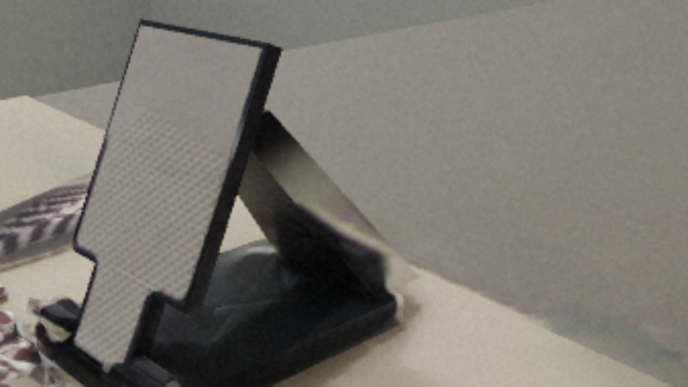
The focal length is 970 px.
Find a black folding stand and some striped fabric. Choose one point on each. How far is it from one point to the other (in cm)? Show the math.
Black folding stand: at (145, 220), depth ≈ 30.1 cm
Striped fabric: at (1, 235), depth ≈ 42.8 cm
Offset across the image ≈ 8.3 cm
Depth offset = 42.8 − 30.1 = 12.7 cm
Straight-line distance = √(offset across the image² + depth offset²) = √(8.3² + 12.7²) = 15.2 cm
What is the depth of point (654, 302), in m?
0.373
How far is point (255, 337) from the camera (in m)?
0.326
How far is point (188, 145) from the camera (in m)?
0.292
